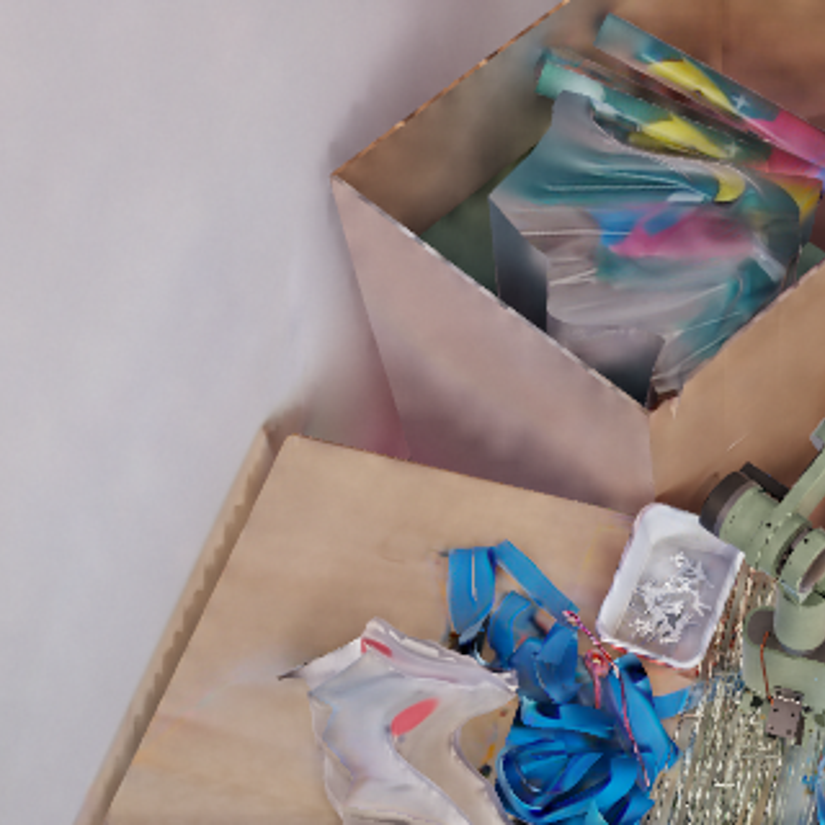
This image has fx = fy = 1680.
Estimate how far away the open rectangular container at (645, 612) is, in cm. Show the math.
Actual size ≈ 11.7 cm
Edge pixels: (618, 567), (724, 609)
Size in the image = √((724 − 618)² + (609 − 567)²) = 114 px
Distance = focal length × actual size / size in the image = 1680 × 11.7 / 114 = 172.4 cm
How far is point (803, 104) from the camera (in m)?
2.255
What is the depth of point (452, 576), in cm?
180.4
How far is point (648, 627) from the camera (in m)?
1.746
